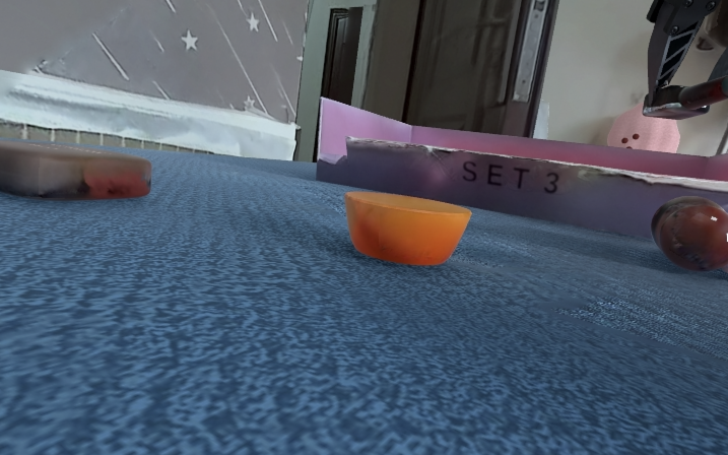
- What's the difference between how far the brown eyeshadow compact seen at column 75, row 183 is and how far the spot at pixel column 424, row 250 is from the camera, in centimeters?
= 2.4
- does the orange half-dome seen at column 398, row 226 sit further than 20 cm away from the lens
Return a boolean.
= False
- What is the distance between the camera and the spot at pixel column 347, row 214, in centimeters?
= 13.8
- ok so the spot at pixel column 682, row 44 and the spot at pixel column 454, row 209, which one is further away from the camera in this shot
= spot at pixel column 682, row 44
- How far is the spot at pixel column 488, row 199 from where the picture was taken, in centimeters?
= 33.0
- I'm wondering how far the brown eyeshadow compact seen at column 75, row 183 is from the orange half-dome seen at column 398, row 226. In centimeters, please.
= 11.1
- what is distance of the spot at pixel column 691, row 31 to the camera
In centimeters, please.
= 31.4
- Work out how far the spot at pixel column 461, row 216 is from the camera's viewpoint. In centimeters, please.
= 12.9
